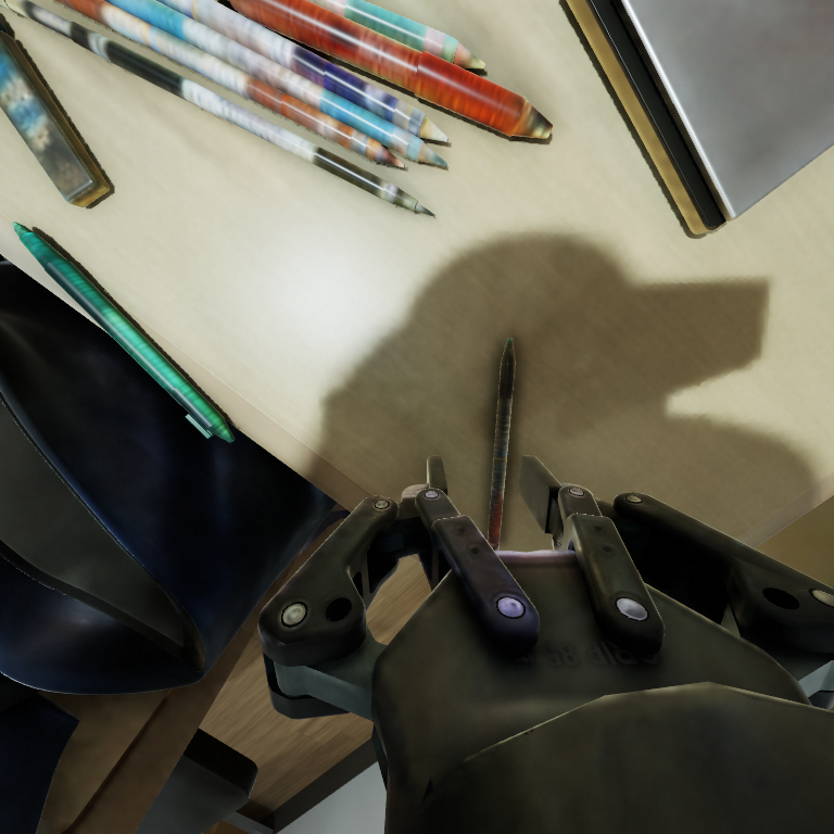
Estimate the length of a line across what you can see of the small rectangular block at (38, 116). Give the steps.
True span ≈ 2.0 cm
Opposite edges: (17, 130), (56, 105)
Apparent span = √((56 − 17)² + (130 − 105)²) = 46 px
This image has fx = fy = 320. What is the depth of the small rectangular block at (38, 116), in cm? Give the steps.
Depth = focal length × true span / apparent span = 320 × 2.0 / 46 = 13.9 cm
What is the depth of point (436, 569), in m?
0.101
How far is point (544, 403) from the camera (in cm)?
18.4
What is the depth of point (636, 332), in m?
0.171
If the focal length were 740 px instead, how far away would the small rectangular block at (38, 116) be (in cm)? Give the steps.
Depth = focal length × true span / apparent span = 740 × 2.0 / 46 = 32.2 cm
